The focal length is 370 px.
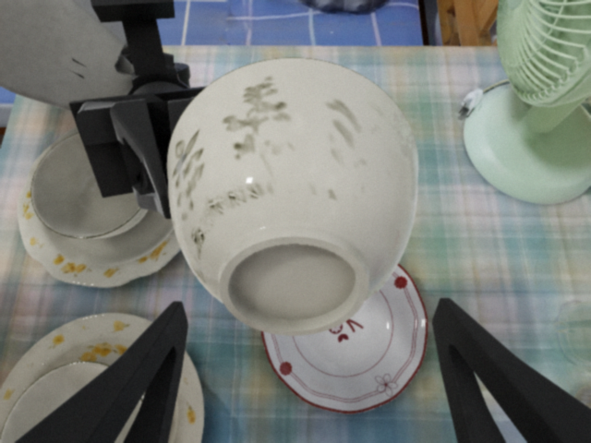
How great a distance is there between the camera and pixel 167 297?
1.475 feet

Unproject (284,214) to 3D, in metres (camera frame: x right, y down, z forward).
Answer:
(-0.004, -0.002, 0.128)

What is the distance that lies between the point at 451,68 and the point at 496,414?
0.464 m

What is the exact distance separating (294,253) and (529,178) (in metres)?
0.458

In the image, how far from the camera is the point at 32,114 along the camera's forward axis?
526 millimetres

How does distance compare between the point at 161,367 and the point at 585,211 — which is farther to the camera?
the point at 585,211

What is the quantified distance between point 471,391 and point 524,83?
0.341 m

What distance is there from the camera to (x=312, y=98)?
14.3 cm

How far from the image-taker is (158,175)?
18.0 cm

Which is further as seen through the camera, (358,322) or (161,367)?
(358,322)

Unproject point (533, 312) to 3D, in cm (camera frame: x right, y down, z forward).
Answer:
(28.5, 10.9, 44.8)

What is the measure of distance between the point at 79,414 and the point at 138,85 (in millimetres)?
265

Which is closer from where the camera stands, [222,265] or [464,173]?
[222,265]

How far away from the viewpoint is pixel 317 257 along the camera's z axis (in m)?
0.138

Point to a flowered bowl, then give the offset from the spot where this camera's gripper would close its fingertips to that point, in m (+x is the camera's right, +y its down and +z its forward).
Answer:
(267, 148), offset (-0.015, -0.058, -0.002)

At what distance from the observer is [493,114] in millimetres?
504

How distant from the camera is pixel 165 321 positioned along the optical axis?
118mm

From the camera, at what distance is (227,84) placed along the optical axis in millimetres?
157
